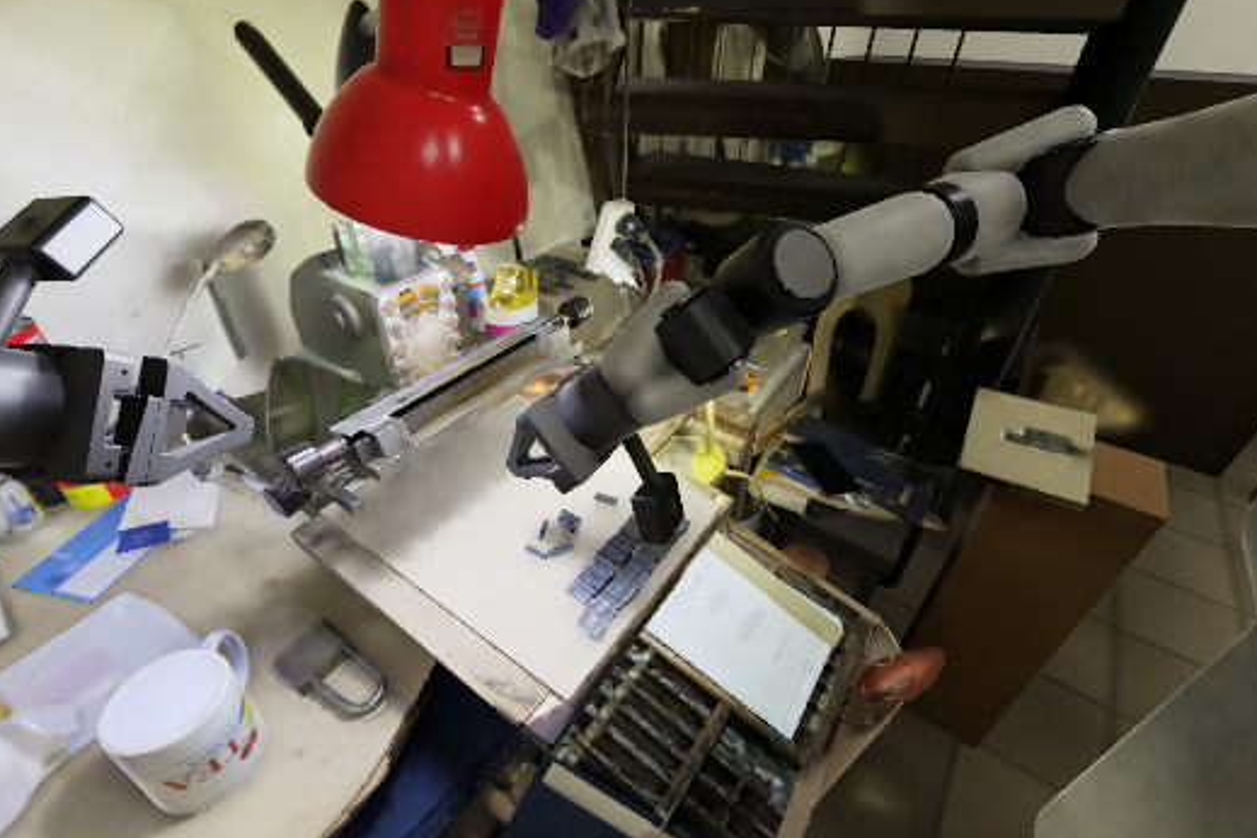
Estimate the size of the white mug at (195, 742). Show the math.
True span ≈ 12.6 cm
Endpoints: (155, 661), (224, 799)
Span in the image = √((224 - 155)² + (799 - 661)²) = 154 px
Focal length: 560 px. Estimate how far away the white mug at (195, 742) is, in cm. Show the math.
Distance from the camera = focal length × true span / span in the image = 560 × 12.6 / 154 = 45.8 cm
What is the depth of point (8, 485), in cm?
66.7
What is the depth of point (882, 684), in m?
0.904
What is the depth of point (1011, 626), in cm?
113.6
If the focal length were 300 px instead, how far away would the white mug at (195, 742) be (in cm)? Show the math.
Distance from the camera = focal length × true span / span in the image = 300 × 12.6 / 154 = 24.5 cm
